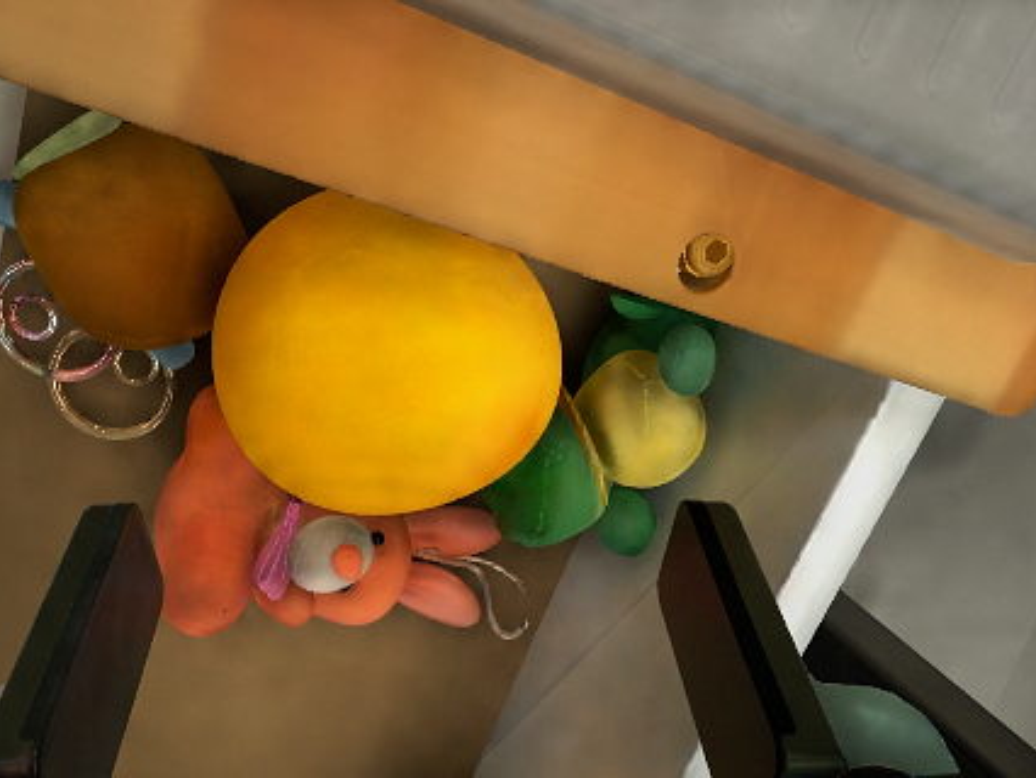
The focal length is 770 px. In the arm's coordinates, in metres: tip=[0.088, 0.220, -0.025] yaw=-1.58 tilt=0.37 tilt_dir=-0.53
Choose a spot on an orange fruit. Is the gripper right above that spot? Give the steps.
Orange fruit: at (453, 353)
Where the gripper would land: (400, 480)
Gap right in the image ≈ 0.008 m
Gap up in the image ≈ 0.022 m
Image right, in the arm's axes = (cos(yaw), sin(yaw)) = (cos(-1.58), sin(-1.58)) = (-0.009, -1.000)
Image up, in the arm's axes = (-sin(yaw), cos(yaw)) = (1.000, -0.009)
Move = gap right × image right + gap up × image up = 0.008 × (-0.009, -1.000) + 0.022 × (1.000, -0.009) = (0.022, -0.008) m
Target = tip + move = (0.088, 0.220) + (0.022, -0.008) = (0.110, 0.212) m
Length of the move = √(0.022² + (-0.008)²) = 0.023 m
Lined up (within 0.02 m)? 0.023 ≥ 0.02, so no
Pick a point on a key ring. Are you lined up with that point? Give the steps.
Key ring: at (62, 404)
Where the gripper would land: (400, 480)
Gap right in the image ≈ -0.070 m
Gap up in the image ≈ -0.008 m (measured in the arm's xy plane; from this camera angle, the point appears above the landing spot)
Image right, in the arm's axes = (cos(yaw), sin(yaw)) = (cos(-1.58), sin(-1.58)) = (-0.009, -1.000)
Image up, in the arm's axes = (-sin(yaw), cos(yaw)) = (1.000, -0.009)
Move = gap right × image right + gap up × image up = -0.070 × (-0.009, -1.000) + (-0.008) × (1.000, -0.009) = (-0.007, 0.070) m
Target = tip + move = (0.088, 0.220) + (-0.007, 0.070) = (0.081, 0.290) m
Length of the move = √((-0.007)² + 0.070²) = 0.070 m
Lined up (within 0.02 m)? 0.070 ≥ 0.02, so no
